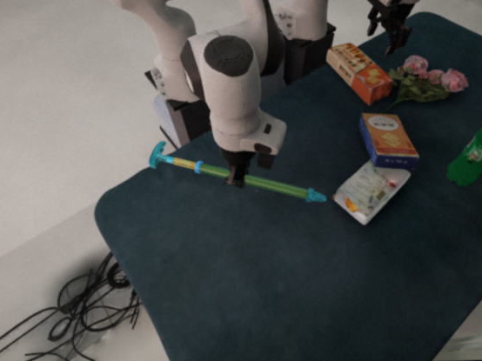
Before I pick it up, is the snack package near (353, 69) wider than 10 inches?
No.
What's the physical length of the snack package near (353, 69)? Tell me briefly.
Maybe 9.2 inches.
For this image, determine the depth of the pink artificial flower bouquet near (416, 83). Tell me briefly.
The depth is 37.5 inches.
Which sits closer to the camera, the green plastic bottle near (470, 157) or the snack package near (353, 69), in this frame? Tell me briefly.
The green plastic bottle sits closer.
